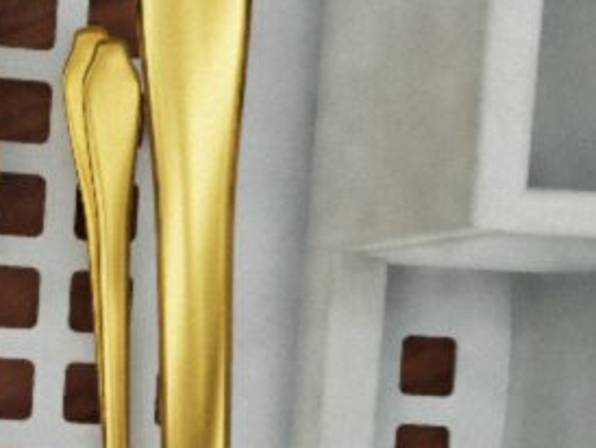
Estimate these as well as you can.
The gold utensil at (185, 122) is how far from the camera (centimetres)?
Approximately 12.2 cm.
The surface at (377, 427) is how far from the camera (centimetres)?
Approximately 27.1 cm.
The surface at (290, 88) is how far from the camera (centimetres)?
Approximately 27.0 cm.
